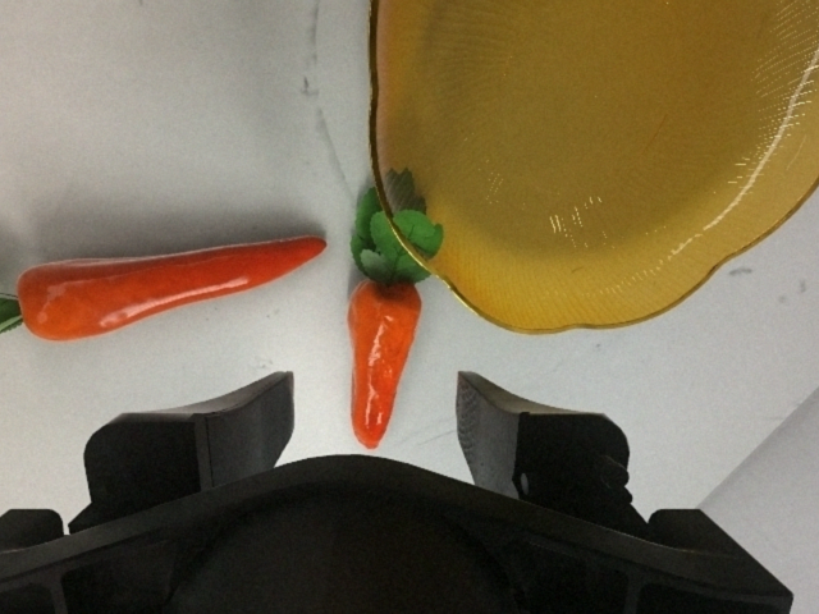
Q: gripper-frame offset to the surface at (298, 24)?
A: 33 millimeters left, then 155 millimeters up, then 46 millimeters forward
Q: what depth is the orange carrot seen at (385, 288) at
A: 212 millimeters
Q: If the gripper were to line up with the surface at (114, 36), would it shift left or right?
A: Left
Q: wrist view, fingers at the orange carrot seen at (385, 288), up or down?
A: Up
